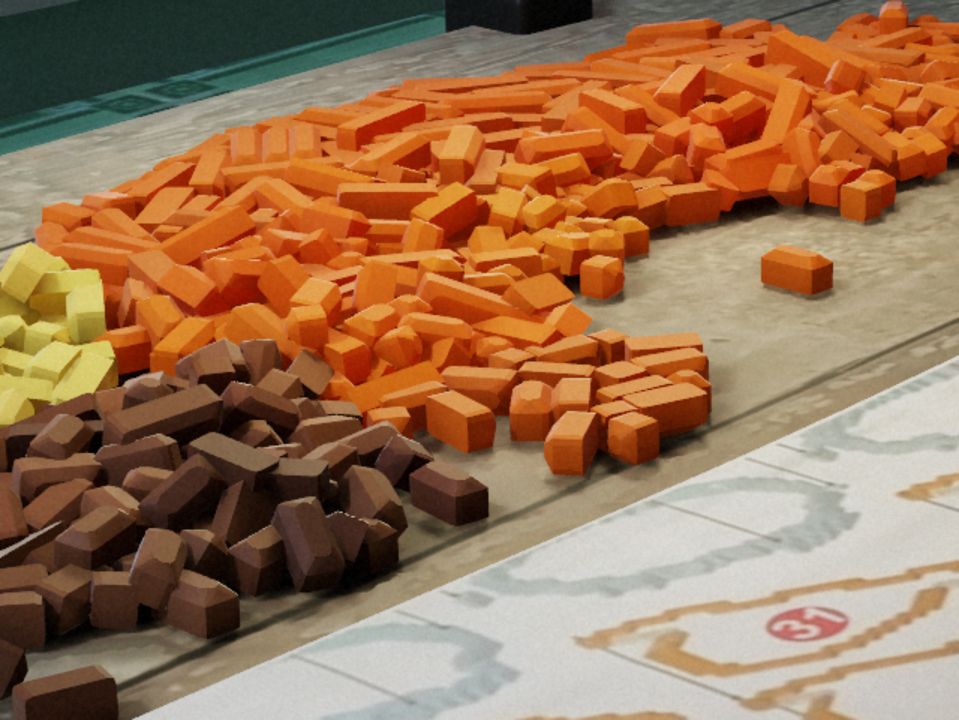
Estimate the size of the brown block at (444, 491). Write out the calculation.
Actual size ≈ 1.6 cm
Edges: (410, 474), (488, 513)
Apparent size = √((488 - 410)² + (513 - 474)²) = 87 px
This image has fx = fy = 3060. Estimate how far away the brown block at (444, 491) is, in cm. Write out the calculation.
Depth = focal length × actual size / apparent size = 3060 × 1.6 / 87 = 56.3 cm
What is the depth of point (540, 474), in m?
0.551
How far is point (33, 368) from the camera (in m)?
0.578
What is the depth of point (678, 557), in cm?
50.8
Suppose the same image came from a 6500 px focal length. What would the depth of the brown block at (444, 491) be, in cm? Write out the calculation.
Depth = focal length × actual size / apparent size = 6500 × 1.6 / 87 = 119.5 cm
